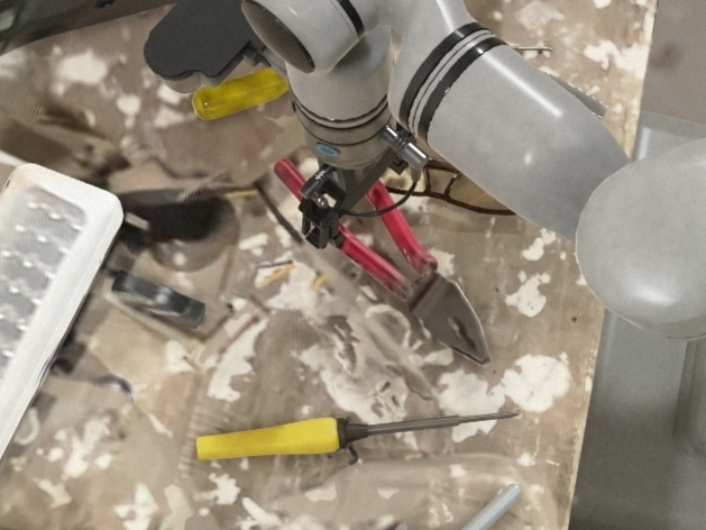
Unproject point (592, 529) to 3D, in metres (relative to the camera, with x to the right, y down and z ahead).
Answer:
(0.236, 0.261, 1.493)

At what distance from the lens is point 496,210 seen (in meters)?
1.109

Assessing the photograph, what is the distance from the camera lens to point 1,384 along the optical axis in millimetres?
1000

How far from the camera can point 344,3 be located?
2.282ft

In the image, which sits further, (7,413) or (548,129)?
(7,413)

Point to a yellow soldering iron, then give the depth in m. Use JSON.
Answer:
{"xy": [310, 430], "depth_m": 1.020}

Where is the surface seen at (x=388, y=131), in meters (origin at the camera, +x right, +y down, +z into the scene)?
(0.020, -0.076, 0.860)

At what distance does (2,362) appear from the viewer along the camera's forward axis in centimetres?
100.6

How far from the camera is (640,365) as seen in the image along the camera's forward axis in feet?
5.067

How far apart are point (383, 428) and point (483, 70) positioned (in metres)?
0.411

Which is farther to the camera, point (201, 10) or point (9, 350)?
point (9, 350)

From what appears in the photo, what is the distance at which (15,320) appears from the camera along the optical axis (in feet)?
3.343

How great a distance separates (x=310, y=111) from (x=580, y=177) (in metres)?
0.202

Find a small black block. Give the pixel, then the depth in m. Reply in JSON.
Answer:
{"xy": [130, 292], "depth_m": 1.054}

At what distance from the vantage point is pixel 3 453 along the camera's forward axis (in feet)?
3.277

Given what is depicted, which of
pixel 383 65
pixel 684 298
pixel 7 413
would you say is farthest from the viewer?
pixel 7 413

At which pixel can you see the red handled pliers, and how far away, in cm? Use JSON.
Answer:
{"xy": [431, 305], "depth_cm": 106.4}

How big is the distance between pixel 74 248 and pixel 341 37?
1.313ft

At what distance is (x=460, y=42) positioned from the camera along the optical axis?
67.2 cm

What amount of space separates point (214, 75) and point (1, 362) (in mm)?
283
